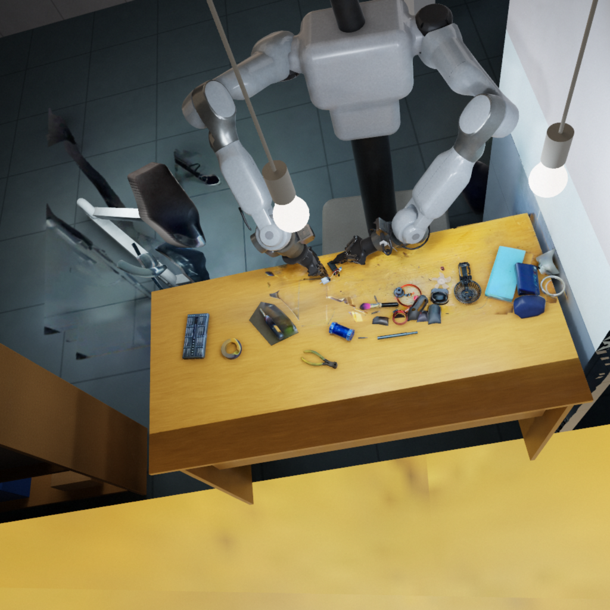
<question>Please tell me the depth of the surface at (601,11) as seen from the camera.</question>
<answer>1.10 m</answer>
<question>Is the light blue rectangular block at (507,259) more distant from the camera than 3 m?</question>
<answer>No</answer>
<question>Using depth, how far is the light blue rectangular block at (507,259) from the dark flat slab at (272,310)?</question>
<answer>0.72 m</answer>
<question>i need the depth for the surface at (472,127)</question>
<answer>1.36 m</answer>
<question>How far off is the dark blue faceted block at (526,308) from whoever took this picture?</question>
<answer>1.59 m</answer>
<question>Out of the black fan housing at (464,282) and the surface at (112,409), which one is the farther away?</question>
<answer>The surface at (112,409)</answer>
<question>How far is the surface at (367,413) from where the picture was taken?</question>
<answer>1.57 m</answer>
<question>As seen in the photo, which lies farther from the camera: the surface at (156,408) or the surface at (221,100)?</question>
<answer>The surface at (156,408)</answer>
